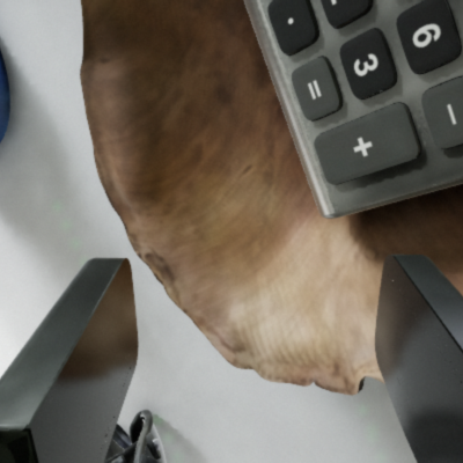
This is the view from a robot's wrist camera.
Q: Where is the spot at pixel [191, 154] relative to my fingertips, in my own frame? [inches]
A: left by 1in, up by 0in, forward by 3in
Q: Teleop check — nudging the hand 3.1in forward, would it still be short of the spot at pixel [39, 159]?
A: yep
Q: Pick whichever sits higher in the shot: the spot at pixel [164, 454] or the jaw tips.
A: the jaw tips
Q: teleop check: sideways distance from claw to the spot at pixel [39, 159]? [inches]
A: left by 5in
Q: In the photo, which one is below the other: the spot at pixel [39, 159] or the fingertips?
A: the fingertips
